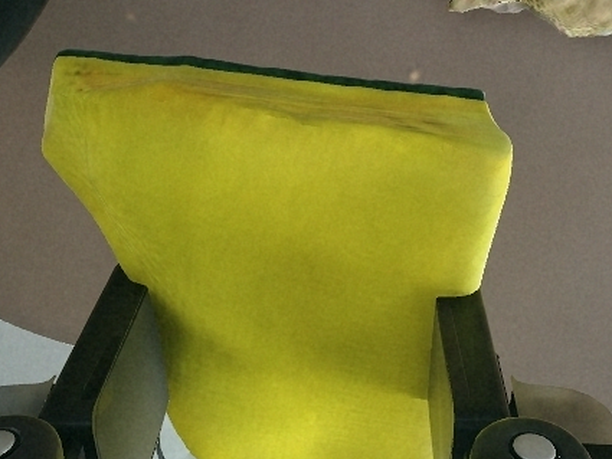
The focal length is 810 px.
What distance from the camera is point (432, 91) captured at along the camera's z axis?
0.360 ft

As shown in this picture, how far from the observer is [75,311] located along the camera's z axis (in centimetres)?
37.6

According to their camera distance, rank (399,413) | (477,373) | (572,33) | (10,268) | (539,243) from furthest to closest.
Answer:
(10,268)
(539,243)
(572,33)
(399,413)
(477,373)

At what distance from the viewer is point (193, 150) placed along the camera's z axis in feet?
0.318

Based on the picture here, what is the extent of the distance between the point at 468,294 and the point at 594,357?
300mm

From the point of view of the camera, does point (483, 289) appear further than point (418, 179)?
Yes

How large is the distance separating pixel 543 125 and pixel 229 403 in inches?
8.35

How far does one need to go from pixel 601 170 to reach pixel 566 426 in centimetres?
24.1

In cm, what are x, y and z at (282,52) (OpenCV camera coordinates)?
(-0.8, -6.1, 28.5)

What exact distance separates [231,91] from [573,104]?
0.221 metres

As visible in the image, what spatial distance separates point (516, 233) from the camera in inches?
13.04

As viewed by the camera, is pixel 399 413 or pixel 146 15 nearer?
pixel 399 413

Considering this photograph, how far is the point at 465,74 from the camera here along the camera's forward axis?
0.937 feet

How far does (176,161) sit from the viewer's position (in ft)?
0.323

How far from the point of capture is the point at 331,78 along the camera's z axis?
0.362ft

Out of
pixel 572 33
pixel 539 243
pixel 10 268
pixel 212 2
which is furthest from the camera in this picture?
pixel 10 268

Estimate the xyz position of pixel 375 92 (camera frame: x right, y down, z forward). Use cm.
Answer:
(0.9, -1.8, 10.8)

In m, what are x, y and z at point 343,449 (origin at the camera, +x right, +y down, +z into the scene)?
(0.006, 0.036, 0.132)

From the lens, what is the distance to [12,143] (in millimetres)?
317

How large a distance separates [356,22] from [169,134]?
0.629 ft

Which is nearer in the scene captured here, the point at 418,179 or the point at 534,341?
the point at 418,179

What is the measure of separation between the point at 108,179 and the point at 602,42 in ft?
0.723

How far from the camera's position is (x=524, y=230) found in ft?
1.083
